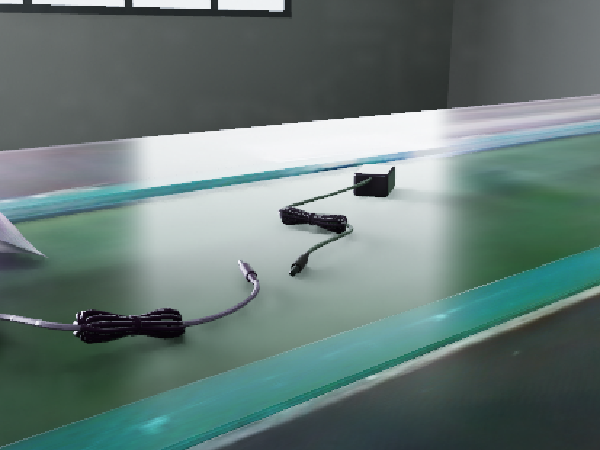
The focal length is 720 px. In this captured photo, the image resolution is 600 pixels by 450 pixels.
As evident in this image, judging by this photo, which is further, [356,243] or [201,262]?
[356,243]

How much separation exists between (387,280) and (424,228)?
155 mm

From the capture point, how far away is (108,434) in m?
0.31

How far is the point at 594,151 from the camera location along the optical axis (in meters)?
1.10

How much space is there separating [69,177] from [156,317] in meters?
0.49

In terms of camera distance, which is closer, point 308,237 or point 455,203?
point 308,237

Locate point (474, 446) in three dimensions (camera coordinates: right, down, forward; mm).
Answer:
(75, 96, 306)

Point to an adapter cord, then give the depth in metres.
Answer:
(160, 327), 0.415 metres

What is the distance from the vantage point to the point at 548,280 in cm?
50.3

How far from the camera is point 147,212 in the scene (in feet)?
2.38

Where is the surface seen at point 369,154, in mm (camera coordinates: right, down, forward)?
(98, -98, 1014)

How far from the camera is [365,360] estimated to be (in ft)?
1.25

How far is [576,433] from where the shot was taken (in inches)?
12.45

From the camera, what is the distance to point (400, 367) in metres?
0.38

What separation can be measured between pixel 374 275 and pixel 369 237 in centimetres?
10.3

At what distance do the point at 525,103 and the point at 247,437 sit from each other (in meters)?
1.58

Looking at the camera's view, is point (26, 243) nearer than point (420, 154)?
Yes

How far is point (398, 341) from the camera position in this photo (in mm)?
404
